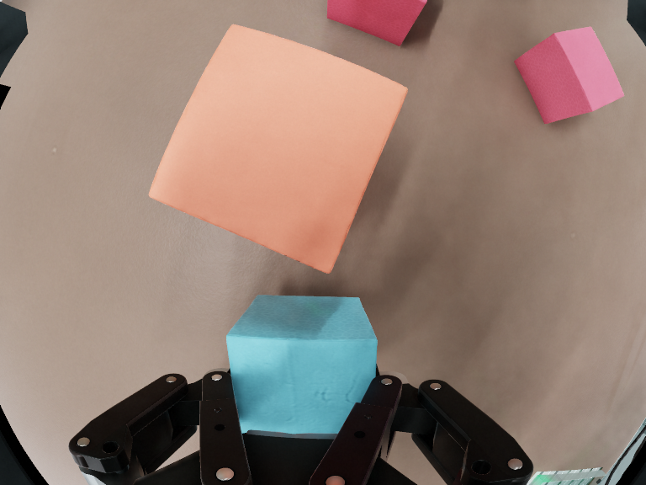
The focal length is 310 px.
Guess how far the point at (357, 386) is from the lens. Answer in cm. A rough figure will do.

It's roughly 12 centimeters from the lens.

what is the distance from camera to the point at (242, 320) minus the distance to the orange block at pixel (296, 171)
Answer in cm. A rough figure will do.

5 centimeters, approximately.

Distance between the point at (409, 197) and the orange block at pixel (296, 171) please
Answer in cm. A rough figure will do.

About 14 centimeters.

Need the farther of the point at (593, 402) and the point at (224, 201) from the camera.

The point at (593, 402) is deeper.

What distance is the point at (409, 197) from the camera at? Answer in cm. A rough figure will do.

The depth is 20 centimeters.

between the point at (357, 54) and the point at (219, 182) which is further from camera

My answer is the point at (357, 54).

